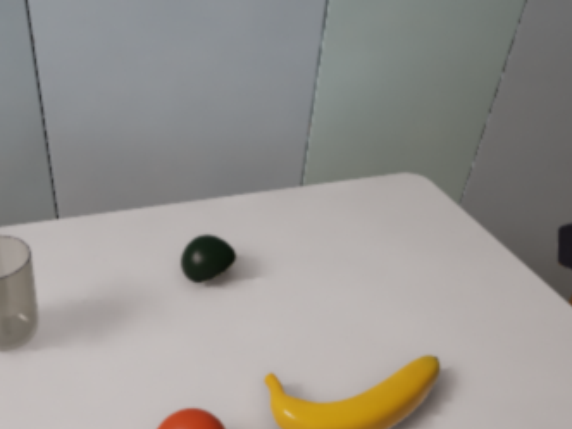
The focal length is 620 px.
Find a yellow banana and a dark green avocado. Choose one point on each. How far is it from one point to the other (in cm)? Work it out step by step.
Yellow banana: at (364, 417), depth ≈ 53.1 cm
Dark green avocado: at (198, 262), depth ≈ 68.6 cm
Difference in the image plane ≈ 20.7 cm
Depth difference = 68.6 - 53.1 = 15.5 cm
Straight-line distance = sqrt(difference in the image plane^2 + depth difference^2) = sqrt(20.7^2 + 15.5^2) = 25.9 cm
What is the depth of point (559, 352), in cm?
66.7
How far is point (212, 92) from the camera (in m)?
0.896
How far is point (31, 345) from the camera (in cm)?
61.0
